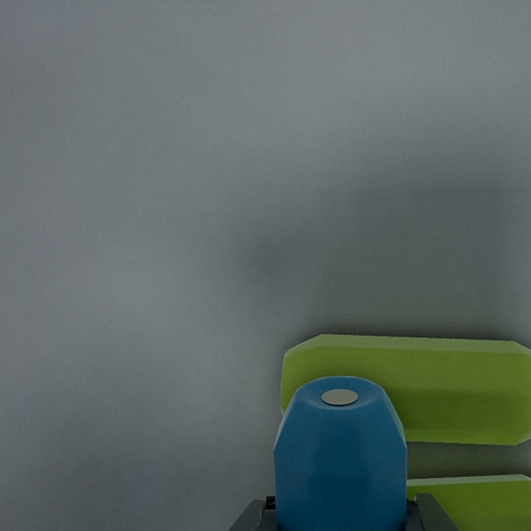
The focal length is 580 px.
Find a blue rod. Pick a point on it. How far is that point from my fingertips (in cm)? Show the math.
Where the fingertips would meet: pixel (343, 528), depth: about 9.3 cm
Blue rod: pixel (336, 468), depth: about 7.5 cm
Forward = object depth - fingertip depth = 7.5 - 9.3 = -1.8 cm
Right of the fingertips: about -0.1 cm
Down from the fingertips: about -1.6 cm
Total distance = sqrt(forward^2 + right^2 + down^2) = sqrt((-1.8)^2 + (-0.1)^2 + (-1.6)^2) = 2.4 cm
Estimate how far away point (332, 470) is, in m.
0.075
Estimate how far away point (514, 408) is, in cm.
10.5
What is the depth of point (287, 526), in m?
0.081
